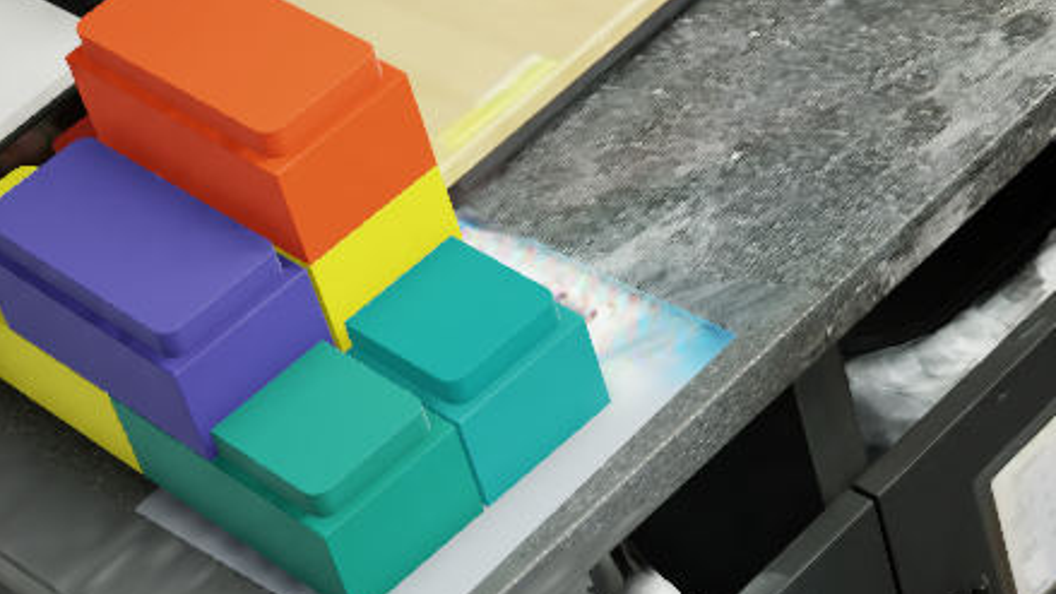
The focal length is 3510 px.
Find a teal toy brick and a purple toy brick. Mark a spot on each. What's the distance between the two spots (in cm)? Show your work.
Teal toy brick: pixel (532, 395), depth ≈ 186.5 cm
Purple toy brick: pixel (167, 289), depth ≈ 184.1 cm
Difference in the image plane ≈ 20.0 cm
Depth difference = 186.5 - 184.1 = 2.4 cm
Distance = √(difference in the image plane² + depth difference²) = √(20.0² + 2.4²) = 20.1 cm
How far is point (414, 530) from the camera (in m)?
1.844
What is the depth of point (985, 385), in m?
2.103
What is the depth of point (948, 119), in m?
2.010
